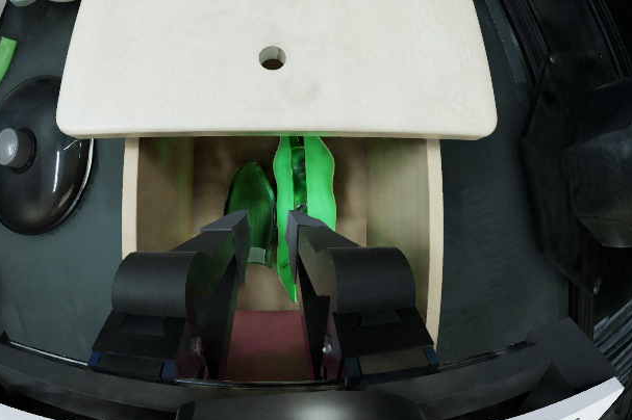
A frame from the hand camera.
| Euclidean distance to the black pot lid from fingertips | 181 millimeters |
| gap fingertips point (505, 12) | 273 millimeters |
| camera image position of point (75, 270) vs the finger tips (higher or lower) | Lower |
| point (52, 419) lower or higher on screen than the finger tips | Lower |
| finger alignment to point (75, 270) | Left by 135 millimeters and down by 59 millimeters |
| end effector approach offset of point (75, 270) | 31 millimeters |
